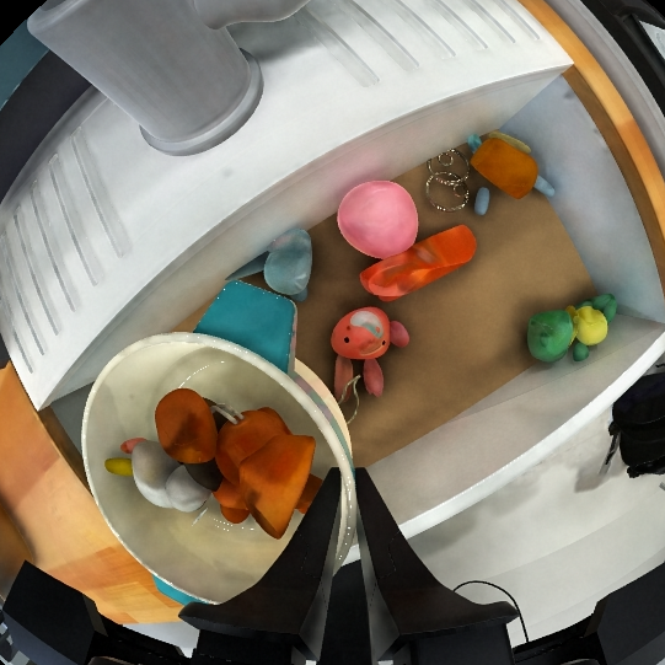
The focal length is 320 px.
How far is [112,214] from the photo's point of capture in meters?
0.103

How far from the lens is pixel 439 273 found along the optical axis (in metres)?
0.170

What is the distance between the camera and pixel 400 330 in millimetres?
181

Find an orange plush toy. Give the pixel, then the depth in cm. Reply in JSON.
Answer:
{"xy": [264, 448], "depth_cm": 10.2}

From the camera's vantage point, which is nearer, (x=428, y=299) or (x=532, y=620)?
(x=428, y=299)

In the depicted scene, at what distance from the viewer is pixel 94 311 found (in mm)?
107

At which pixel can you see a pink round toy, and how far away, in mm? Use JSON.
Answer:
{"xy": [385, 231], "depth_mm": 150}

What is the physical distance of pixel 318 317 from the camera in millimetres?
203

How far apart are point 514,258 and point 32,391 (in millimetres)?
297

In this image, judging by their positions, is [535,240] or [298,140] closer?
[298,140]

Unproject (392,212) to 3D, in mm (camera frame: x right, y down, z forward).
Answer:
(29, -60, 148)

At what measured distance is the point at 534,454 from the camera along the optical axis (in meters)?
0.122

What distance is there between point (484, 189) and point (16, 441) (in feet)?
1.097

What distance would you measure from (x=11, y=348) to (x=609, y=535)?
5.495 feet

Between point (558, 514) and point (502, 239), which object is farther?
point (558, 514)

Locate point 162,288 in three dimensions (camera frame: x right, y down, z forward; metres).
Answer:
(-0.074, -0.020, 0.125)

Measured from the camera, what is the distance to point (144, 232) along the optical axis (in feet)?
0.333

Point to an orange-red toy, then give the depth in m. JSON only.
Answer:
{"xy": [445, 252], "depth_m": 0.168}

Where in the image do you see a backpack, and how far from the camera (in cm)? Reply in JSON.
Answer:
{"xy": [652, 407], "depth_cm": 55.4}

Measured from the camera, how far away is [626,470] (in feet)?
2.329

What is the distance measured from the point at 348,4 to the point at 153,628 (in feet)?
6.953
